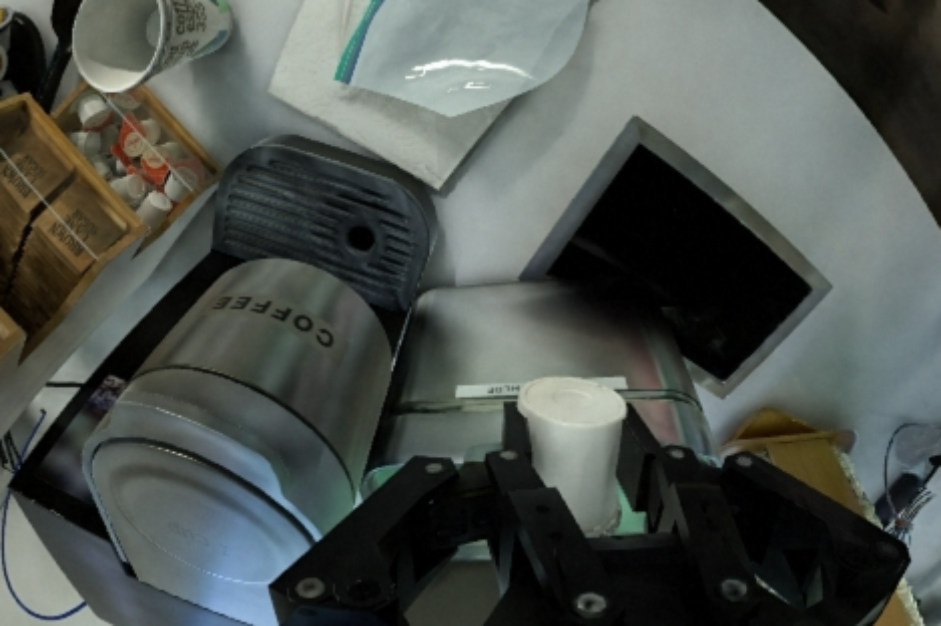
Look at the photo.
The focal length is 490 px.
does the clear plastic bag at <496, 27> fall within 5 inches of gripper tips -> no
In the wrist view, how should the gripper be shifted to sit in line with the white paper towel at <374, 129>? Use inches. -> left 4.6 inches, then up 5.7 inches
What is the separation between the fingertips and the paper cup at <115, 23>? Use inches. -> 16.5 inches
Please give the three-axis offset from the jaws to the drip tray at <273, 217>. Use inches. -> left 8.1 inches, then up 3.0 inches, then forward 9.8 inches
